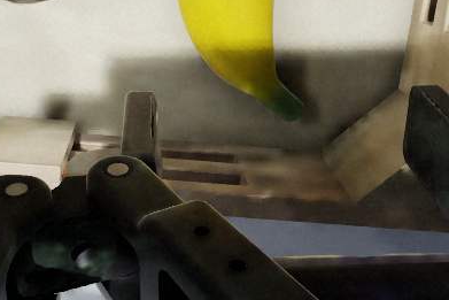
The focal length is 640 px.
Q: How far in front of the end effector tip, along its axis, is the spot at pixel (x=253, y=227)? Give it in cm.
A: 7.7 cm.
Q: In the end effector's frame, what's the up/down move from the current aim to the spot at pixel (x=253, y=227)? Give it in cm.
A: 9.3 cm down.
